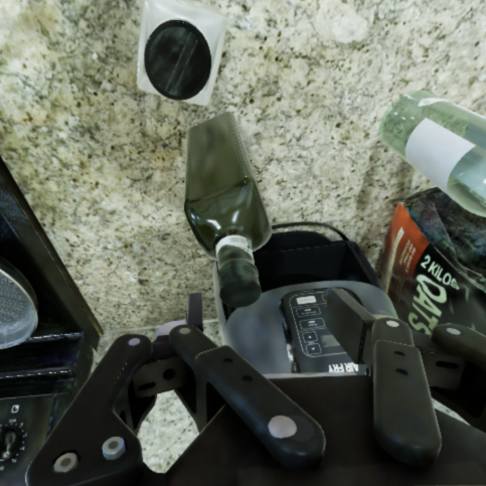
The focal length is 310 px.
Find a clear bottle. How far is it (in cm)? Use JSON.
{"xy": [459, 136], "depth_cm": 32.1}
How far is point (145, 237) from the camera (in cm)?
57.1
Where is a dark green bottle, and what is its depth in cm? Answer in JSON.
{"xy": [244, 227], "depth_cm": 27.1}
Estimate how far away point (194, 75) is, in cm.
25.7
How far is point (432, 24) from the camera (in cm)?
37.1
